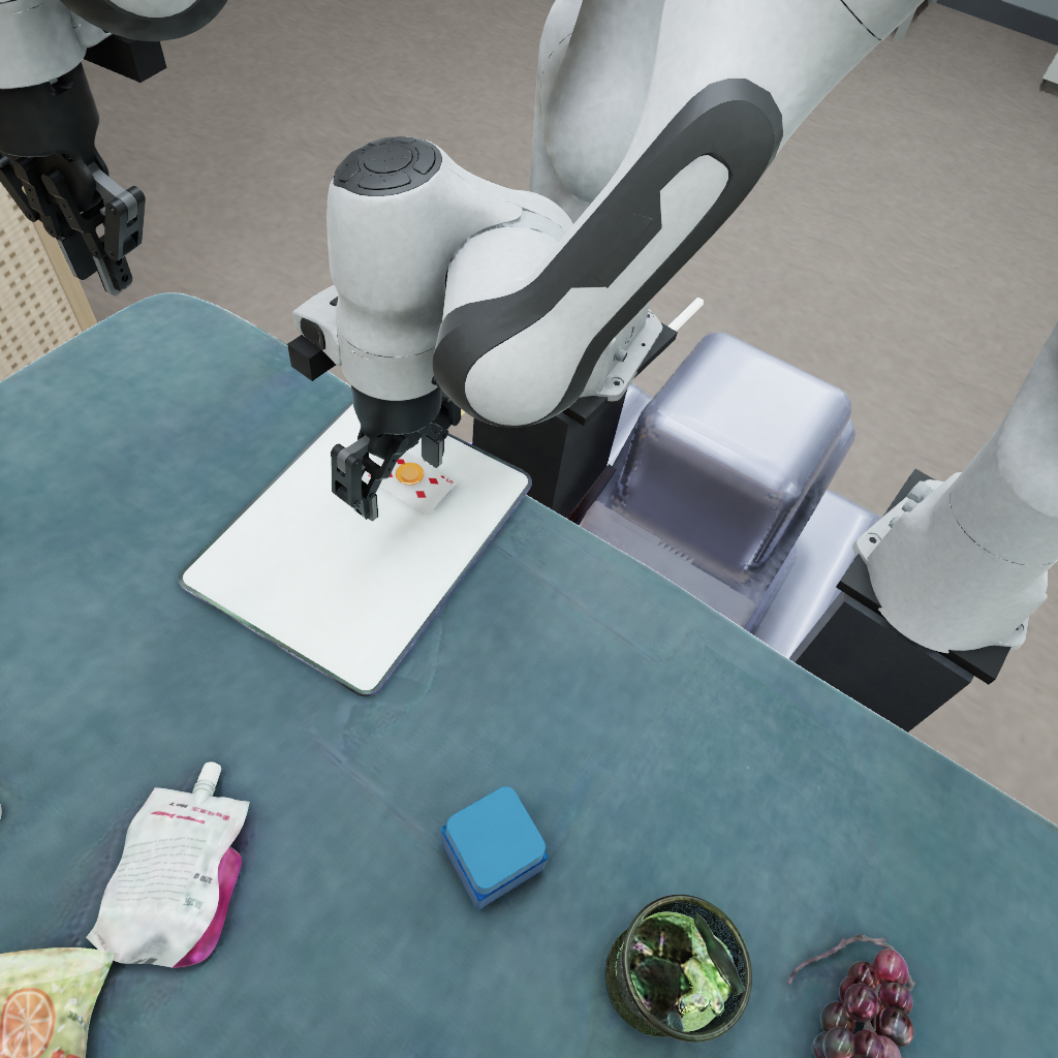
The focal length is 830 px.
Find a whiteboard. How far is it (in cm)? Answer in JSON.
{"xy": [371, 585], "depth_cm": 81.4}
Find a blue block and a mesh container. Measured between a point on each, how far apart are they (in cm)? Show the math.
Blue block: pixel (507, 833), depth ≈ 63.9 cm
Mesh container: pixel (612, 990), depth ≈ 63.4 cm
Difference across the image ≈ 14.3 cm
Depth difference = 63.9 − 63.4 = 0.5 cm
Distance = √(difference across the image² + depth difference²) = √(14.3² + 0.5²) = 14.3 cm
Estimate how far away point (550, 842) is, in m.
0.69
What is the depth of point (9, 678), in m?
0.73
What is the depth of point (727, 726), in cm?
76.9
